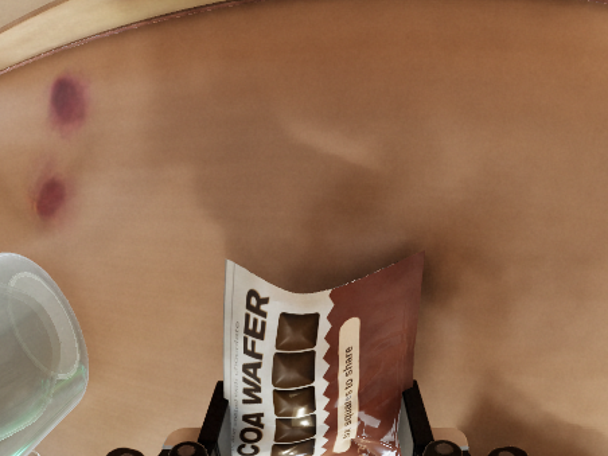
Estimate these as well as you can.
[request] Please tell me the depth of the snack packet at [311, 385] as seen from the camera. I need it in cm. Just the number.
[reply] 12.6
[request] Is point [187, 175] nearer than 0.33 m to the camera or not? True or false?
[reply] True.
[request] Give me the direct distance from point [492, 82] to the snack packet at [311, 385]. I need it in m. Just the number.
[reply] 0.117
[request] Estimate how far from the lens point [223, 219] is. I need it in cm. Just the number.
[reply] 17.5
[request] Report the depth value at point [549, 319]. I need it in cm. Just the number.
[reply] 14.2
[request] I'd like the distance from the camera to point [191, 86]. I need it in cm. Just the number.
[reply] 16.6
